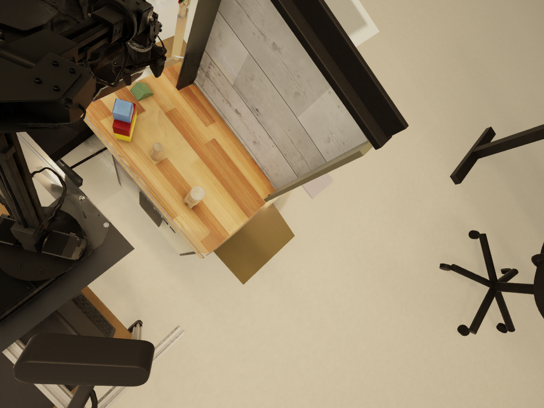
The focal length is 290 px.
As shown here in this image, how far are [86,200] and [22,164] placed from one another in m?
0.288

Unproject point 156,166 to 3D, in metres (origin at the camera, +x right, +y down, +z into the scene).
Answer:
(-0.251, -0.081, 0.624)

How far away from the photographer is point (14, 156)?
0.872 feet

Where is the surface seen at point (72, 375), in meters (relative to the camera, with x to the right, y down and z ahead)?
(-0.146, 0.126, 0.210)

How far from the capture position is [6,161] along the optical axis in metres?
0.250

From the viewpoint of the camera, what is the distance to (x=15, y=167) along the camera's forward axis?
0.265 meters

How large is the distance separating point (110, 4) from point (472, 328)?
2.026 metres

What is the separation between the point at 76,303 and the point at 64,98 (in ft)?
2.158

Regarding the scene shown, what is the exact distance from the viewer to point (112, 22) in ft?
1.096

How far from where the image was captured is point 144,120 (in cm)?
63.1

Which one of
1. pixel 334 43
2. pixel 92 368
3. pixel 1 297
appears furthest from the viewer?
pixel 1 297

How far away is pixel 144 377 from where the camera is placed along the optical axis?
0.739 ft

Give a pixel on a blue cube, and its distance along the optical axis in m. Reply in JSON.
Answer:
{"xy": [126, 113], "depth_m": 0.534}

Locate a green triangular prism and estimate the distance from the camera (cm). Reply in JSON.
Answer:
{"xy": [138, 92], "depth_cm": 62.6}

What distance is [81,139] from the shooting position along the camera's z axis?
3.377ft

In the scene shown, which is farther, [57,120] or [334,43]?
[334,43]

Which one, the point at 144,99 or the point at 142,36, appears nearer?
the point at 142,36

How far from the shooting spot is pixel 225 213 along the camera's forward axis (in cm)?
66.8

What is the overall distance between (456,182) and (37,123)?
2.147 m
